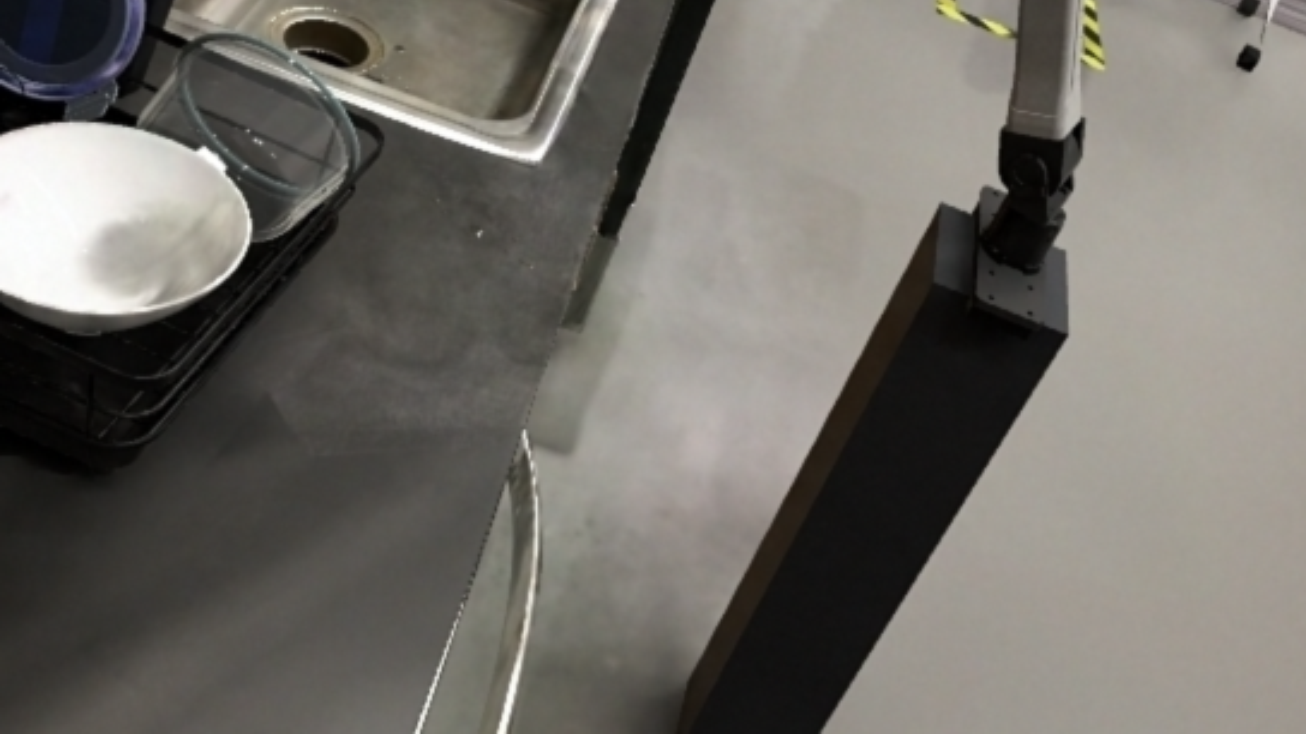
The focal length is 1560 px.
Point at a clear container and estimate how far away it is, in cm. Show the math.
Location: (279, 159)
Edges: (214, 165), (308, 69)
Apparent size = √((308 − 214)² + (165 − 69)²) = 134 px
Actual size ≈ 8.7 cm
Depth = focal length × actual size / apparent size = 1560 × 8.7 / 134 = 101.3 cm
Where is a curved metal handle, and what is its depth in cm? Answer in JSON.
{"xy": [495, 704], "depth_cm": 101.4}
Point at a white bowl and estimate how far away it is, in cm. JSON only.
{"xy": [126, 219], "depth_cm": 102.0}
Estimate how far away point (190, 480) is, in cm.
97.1
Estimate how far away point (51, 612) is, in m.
0.869
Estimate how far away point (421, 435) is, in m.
1.065
